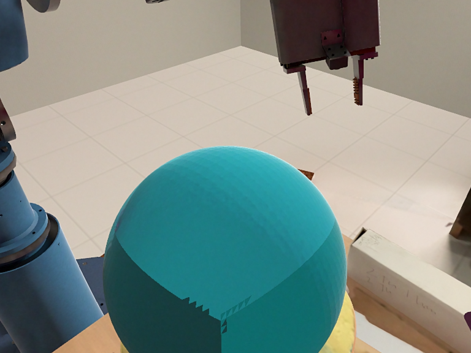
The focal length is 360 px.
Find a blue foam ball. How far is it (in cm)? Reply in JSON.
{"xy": [279, 256], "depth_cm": 9.3}
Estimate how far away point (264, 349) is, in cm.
9.3
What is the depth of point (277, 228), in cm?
9.6
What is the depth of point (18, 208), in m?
0.612
